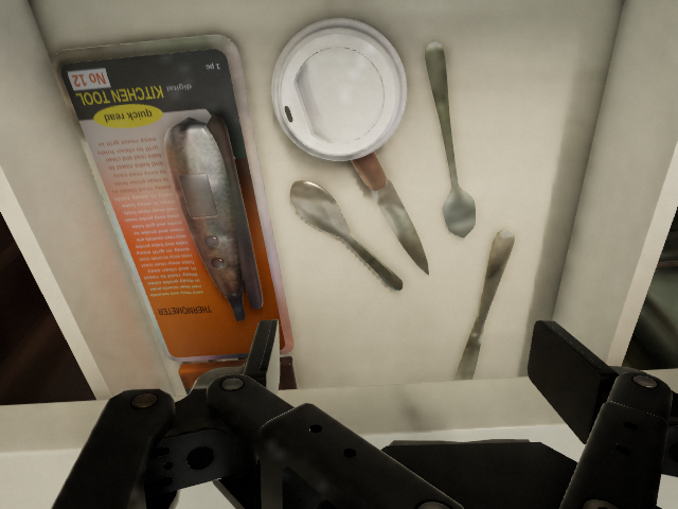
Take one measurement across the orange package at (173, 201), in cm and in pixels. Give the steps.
Physical size ≈ 12.8 cm
Endpoints: (109, 214), (264, 185)
Size in pixels = √((264 − 109)² + (214 − 185)²) = 158 px
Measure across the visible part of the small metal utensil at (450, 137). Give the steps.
Physical size ≈ 15.0 cm
Endpoints: (440, 44), (462, 237)
Size in pixels = √((462 − 440)² + (237 − 44)²) = 194 px
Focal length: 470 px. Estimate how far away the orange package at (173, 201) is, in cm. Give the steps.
Depth = focal length × physical size / size in pixels = 470 × 12.8 / 158 = 38.1 cm
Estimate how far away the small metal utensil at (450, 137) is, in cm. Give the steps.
Depth = focal length × physical size / size in pixels = 470 × 15.0 / 194 = 36.3 cm
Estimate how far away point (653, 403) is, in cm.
10.6
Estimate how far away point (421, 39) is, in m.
0.311
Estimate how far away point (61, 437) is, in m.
0.305
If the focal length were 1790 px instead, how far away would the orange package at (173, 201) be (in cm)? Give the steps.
Depth = focal length × physical size / size in pixels = 1790 × 12.8 / 158 = 145.0 cm
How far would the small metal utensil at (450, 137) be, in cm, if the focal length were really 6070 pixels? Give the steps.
Depth = focal length × physical size / size in pixels = 6070 × 15.0 / 194 = 469.3 cm
